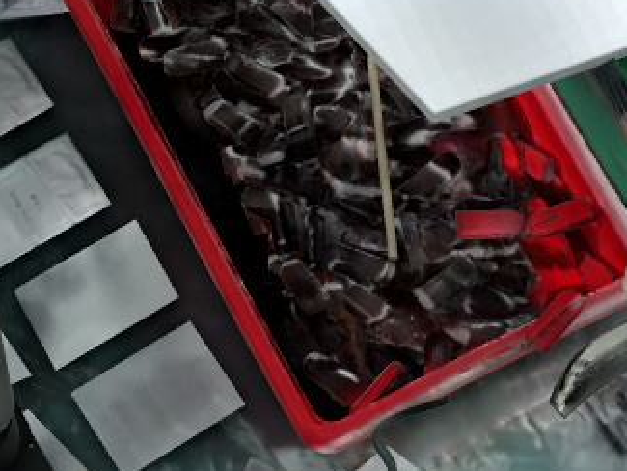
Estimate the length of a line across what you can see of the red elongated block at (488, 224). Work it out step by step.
Physical size ≈ 4.4 cm
Edge pixels: (455, 224), (524, 224)
Apparent size = 524 - 455 = 69 px
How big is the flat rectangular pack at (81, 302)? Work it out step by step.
Physical size ≈ 9.1 cm
Edge pixels: (34, 330), (158, 259)
Apparent size = √((158 - 34)² + (330 - 259)²) = 143 px
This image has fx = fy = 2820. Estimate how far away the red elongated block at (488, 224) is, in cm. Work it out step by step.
Distance = focal length · physical size / apparent size = 2820 · 4.4 / 69 = 179.8 cm
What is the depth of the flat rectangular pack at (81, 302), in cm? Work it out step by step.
Distance = focal length · physical size / apparent size = 2820 · 9.1 / 143 = 179.5 cm
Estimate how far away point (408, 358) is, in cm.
179.8
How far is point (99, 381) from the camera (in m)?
1.792
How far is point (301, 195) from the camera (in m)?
1.816
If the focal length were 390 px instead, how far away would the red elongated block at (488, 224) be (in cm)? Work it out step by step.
Distance = focal length · physical size / apparent size = 390 · 4.4 / 69 = 24.9 cm
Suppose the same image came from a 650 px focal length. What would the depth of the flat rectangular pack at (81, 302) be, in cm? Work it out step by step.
Distance = focal length · physical size / apparent size = 650 · 9.1 / 143 = 41.4 cm
